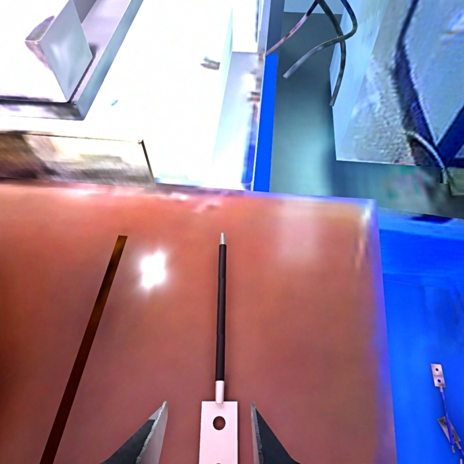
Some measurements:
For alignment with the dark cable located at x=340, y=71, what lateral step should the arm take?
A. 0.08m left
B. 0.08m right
B.

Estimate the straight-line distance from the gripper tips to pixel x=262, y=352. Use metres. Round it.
0.05m

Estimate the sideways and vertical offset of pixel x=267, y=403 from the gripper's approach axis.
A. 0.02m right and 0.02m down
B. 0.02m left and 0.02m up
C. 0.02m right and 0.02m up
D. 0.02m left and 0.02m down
A.

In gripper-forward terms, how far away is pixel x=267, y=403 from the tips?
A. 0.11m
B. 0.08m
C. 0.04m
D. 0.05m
C.

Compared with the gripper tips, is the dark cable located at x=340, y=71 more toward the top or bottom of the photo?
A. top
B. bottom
A.

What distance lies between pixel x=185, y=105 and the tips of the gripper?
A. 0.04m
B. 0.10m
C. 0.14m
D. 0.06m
C.

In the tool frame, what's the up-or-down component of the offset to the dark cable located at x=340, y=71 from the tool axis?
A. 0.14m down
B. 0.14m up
B.

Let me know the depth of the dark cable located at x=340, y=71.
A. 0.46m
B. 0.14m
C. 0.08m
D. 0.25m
D.

